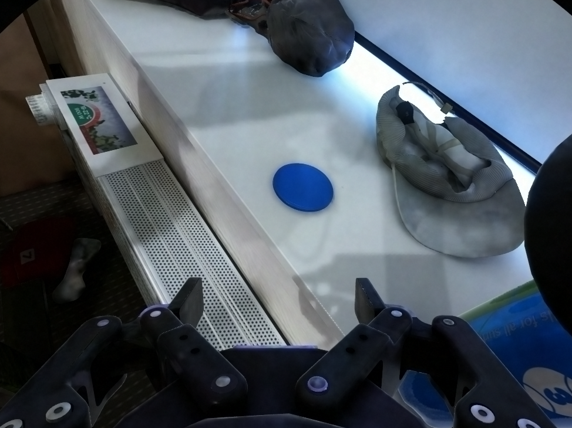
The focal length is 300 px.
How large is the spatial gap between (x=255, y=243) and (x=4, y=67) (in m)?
0.958

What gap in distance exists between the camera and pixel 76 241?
1036 mm

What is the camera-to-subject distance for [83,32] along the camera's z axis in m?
0.759

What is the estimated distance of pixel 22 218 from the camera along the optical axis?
1.062 m

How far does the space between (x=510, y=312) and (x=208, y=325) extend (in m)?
0.360

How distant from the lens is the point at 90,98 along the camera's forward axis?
63.0 cm

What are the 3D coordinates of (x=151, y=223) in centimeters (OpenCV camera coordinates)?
(-22.3, 1.5, 49.5)

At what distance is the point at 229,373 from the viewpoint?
0.280ft

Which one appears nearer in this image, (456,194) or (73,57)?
(456,194)

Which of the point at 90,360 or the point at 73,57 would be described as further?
the point at 73,57

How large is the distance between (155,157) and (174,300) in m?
0.501

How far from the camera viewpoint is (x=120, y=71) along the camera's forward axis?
0.621 metres

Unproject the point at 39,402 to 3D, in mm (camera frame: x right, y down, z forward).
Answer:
(-66, 50, 80)

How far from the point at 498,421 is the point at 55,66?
1.972 meters

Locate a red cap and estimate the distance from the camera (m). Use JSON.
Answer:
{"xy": [32, 250], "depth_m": 0.943}

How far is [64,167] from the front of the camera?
1.154 m

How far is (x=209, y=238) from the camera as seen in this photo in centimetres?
50.4

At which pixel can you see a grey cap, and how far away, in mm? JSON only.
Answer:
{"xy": [458, 200], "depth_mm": 402}

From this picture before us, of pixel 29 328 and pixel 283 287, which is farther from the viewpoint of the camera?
pixel 29 328
